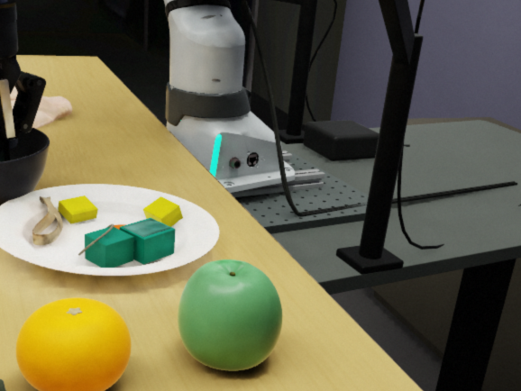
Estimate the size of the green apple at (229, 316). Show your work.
True size ~ 8.3 cm
Edges: (229, 259), (229, 371)
Size in pixels = 371 - 259 = 112 px
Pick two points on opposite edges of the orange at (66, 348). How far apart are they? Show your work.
True size ~ 7.5 cm
Edges: (16, 348), (130, 348)
Size in pixels = 130 - 16 = 114 px
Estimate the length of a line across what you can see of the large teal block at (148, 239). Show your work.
True size ~ 4.4 cm
Edges: (133, 245), (175, 230)
Size in pixels = sqrt((175 - 133)**2 + (245 - 230)**2) = 45 px
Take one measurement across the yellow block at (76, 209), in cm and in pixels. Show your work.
True size ~ 3.6 cm
Edges: (60, 213), (94, 205)
Size in pixels = sqrt((94 - 60)**2 + (213 - 205)**2) = 35 px
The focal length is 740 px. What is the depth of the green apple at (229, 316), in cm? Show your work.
Distance = focal length * true size / size in pixels = 740 * 8.3 / 112 = 54.8 cm
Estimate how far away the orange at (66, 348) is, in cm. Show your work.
Distance = focal length * true size / size in pixels = 740 * 7.5 / 114 = 48.7 cm
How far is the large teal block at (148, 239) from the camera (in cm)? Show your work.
Distance = focal length * true size / size in pixels = 740 * 4.4 / 45 = 72.4 cm
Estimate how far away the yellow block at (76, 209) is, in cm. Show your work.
Distance = focal length * true size / size in pixels = 740 * 3.6 / 35 = 76.1 cm
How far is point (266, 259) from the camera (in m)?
0.743
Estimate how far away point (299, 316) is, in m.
0.643
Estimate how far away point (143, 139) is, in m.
1.075
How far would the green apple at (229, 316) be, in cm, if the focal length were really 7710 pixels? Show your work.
Distance = focal length * true size / size in pixels = 7710 * 8.3 / 112 = 571.4 cm
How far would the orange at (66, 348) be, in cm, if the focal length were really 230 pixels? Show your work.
Distance = focal length * true size / size in pixels = 230 * 7.5 / 114 = 15.1 cm
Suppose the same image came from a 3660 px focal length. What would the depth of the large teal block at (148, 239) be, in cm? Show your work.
Distance = focal length * true size / size in pixels = 3660 * 4.4 / 45 = 357.9 cm
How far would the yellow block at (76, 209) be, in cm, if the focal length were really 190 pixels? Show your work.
Distance = focal length * true size / size in pixels = 190 * 3.6 / 35 = 19.5 cm
